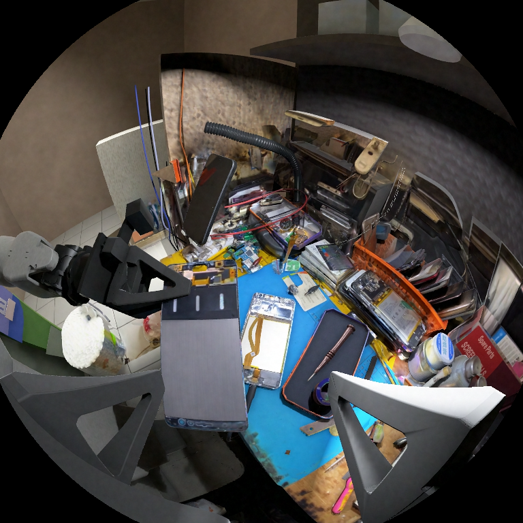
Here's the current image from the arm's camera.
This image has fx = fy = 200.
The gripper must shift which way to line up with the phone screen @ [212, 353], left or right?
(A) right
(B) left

(B)

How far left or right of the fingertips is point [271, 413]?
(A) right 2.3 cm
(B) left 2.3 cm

(A)

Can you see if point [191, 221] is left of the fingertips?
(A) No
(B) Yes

(B)

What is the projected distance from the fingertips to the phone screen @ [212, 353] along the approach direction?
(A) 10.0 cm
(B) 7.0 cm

(B)

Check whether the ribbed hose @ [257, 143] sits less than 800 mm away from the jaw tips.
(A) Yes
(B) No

(A)

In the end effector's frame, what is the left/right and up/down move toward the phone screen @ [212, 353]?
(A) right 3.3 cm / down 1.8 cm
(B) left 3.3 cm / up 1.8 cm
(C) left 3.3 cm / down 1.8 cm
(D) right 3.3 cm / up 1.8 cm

(C)

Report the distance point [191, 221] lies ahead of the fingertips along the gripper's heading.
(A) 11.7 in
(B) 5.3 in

(A)

